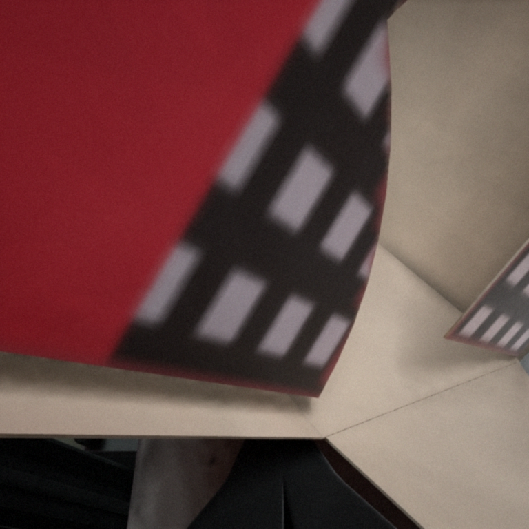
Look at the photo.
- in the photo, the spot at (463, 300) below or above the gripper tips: Above
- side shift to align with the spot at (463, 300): Right: 5.1 cm
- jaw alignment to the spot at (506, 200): Right: 6.2 cm and up: 2.7 cm
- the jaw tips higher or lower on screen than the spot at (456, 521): Higher
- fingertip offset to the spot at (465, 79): Right: 5.7 cm, up: 5.3 cm and forward: 7.8 cm
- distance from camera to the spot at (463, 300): 15.2 cm
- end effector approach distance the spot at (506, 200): 5.1 cm
